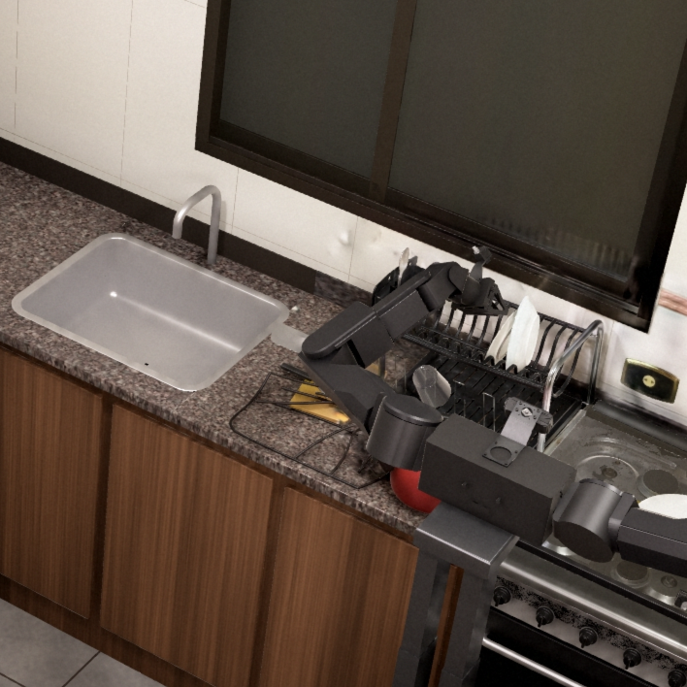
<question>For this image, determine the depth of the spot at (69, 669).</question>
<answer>Approx. 4.86 m</answer>
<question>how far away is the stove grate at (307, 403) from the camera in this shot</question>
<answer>Approx. 4.36 m</answer>
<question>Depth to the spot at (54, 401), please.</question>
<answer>Approx. 4.54 m</answer>
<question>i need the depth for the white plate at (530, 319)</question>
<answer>Approx. 4.26 m</answer>
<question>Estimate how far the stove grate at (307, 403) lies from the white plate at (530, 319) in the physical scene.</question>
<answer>Approx. 0.53 m</answer>
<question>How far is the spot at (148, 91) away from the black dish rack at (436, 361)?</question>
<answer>Approx. 0.95 m</answer>
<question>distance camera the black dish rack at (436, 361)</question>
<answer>Approx. 4.57 m</answer>
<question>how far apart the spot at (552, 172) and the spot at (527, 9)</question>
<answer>Approx. 0.37 m</answer>
